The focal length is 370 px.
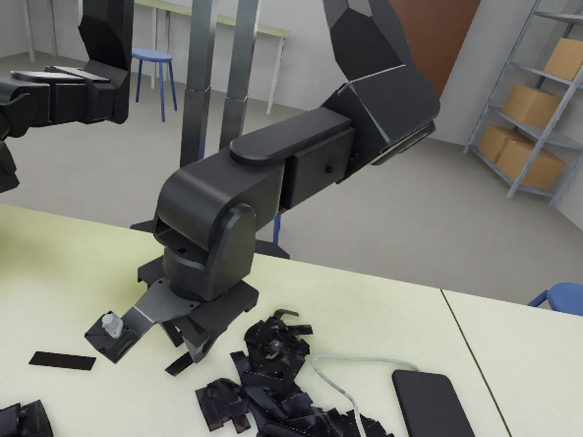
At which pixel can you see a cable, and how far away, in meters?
[344,393], 0.364 meters

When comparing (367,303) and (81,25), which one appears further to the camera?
(81,25)

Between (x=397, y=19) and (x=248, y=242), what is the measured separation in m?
0.45

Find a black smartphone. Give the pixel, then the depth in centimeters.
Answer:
(416, 392), 42.3 centimeters

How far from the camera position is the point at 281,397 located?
0.38 metres

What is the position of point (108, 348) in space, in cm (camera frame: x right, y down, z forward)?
(-13.1, 9.3, 26.7)

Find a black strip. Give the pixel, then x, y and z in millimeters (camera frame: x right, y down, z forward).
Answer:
[51,360], at (-236, 140, 366)

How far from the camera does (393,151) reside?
50.6 centimetres

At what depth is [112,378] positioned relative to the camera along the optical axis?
1.205 ft

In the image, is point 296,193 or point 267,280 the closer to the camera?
point 296,193

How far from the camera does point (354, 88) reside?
0.39 meters

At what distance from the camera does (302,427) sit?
0.36 meters

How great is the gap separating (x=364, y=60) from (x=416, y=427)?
47.8 centimetres

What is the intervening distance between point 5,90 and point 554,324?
875 millimetres

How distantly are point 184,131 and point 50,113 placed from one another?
13.05 inches

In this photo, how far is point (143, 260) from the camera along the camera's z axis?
1.691ft

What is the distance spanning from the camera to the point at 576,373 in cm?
51.7

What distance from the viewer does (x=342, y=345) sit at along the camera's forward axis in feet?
1.53

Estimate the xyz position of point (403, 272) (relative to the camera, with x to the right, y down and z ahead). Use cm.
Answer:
(57.2, 27.4, 193.1)

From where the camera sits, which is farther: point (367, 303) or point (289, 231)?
point (289, 231)
